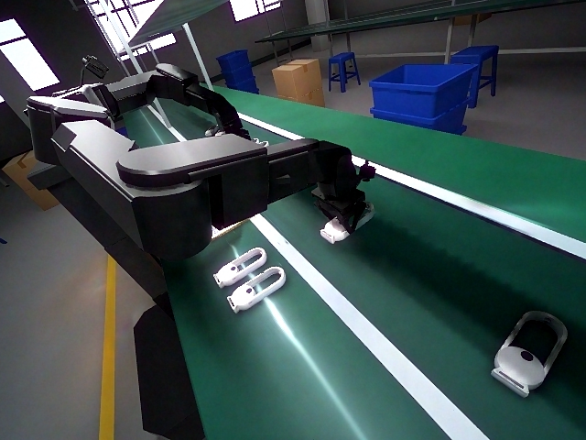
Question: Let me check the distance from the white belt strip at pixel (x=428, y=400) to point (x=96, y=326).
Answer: 196.1 cm

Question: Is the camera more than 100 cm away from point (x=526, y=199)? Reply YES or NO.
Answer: NO

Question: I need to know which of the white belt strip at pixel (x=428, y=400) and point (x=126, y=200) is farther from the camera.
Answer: the white belt strip at pixel (x=428, y=400)

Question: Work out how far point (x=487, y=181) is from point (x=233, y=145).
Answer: 70.3 cm

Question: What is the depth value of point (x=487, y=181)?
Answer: 71.7 cm

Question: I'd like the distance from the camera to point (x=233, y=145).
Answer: 33.1 cm

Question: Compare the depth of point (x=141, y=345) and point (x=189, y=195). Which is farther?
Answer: point (x=141, y=345)

